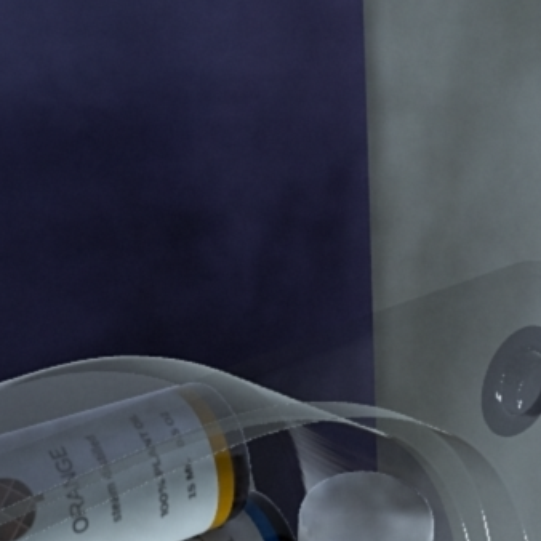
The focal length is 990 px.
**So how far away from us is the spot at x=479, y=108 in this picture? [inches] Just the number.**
8.3

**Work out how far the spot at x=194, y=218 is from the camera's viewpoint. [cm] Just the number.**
17.2

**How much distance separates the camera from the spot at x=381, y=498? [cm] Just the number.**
15.8

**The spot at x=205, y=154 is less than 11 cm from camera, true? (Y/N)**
N.

